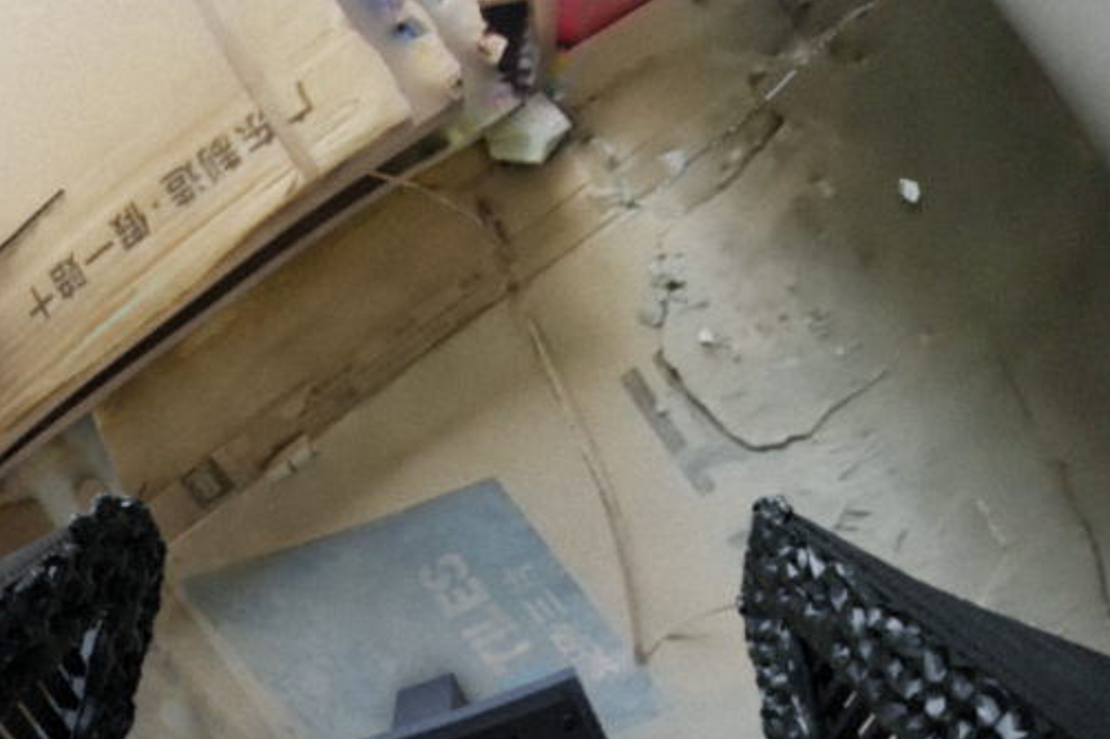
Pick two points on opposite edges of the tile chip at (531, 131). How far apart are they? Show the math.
Physical span ≈ 5.3 cm
Edges: (496, 161), (559, 110)
Apparent span = √((559 - 496)² + (161 - 110)²) = 81 px
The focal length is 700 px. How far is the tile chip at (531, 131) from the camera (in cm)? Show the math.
Depth = focal length · physical span / apparent span = 700 · 5.3 / 81 = 45.8 cm
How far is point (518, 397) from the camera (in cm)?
44.1
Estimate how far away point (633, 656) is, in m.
0.443
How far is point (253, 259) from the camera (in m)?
0.413
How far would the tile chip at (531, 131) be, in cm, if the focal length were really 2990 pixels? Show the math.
Depth = focal length · physical span / apparent span = 2990 · 5.3 / 81 = 195.6 cm
